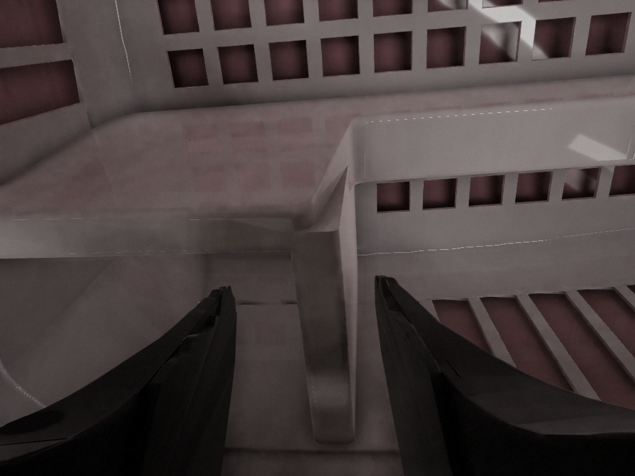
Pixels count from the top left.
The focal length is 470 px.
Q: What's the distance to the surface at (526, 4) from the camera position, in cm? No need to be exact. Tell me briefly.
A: The surface at (526, 4) appears at a camera distance of 17 centimetres.
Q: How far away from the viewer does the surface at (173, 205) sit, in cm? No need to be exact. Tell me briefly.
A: In this image, the depth of the surface at (173, 205) is roughly 11 centimetres.
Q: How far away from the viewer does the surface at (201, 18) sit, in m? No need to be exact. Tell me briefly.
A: The surface at (201, 18) appears at a camera distance of 0.17 metres.
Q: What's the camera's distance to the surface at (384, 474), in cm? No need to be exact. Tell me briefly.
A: In camera coordinates, the surface at (384, 474) has a depth of 13 centimetres.
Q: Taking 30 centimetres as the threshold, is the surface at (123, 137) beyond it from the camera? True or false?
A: False
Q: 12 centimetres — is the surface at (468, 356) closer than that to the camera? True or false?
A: True
